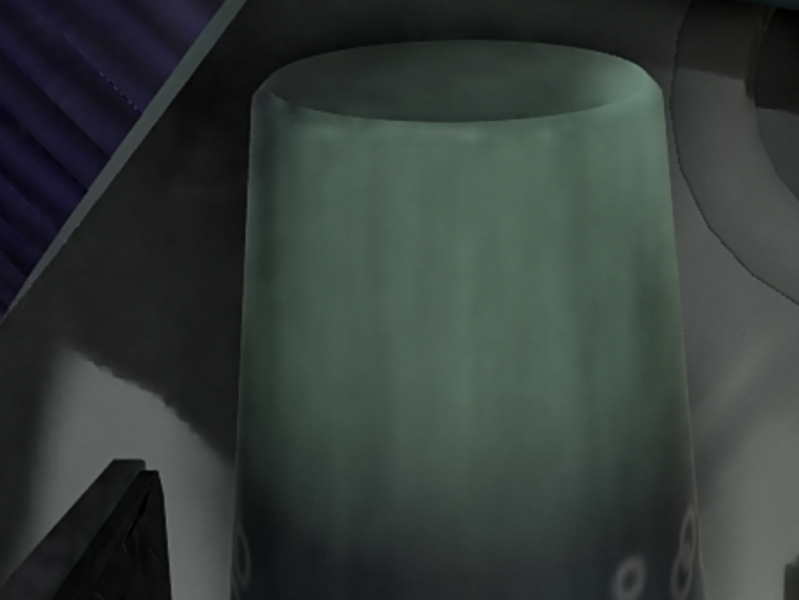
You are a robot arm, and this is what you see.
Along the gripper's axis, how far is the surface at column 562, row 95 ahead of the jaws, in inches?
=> 0.4 in
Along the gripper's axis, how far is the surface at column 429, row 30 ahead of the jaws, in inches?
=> 2.0 in
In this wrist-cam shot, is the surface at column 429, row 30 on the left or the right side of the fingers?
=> Left
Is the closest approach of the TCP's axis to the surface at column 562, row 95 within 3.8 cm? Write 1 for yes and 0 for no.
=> 0
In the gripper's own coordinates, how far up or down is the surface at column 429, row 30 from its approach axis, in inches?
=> Up 2.4 in
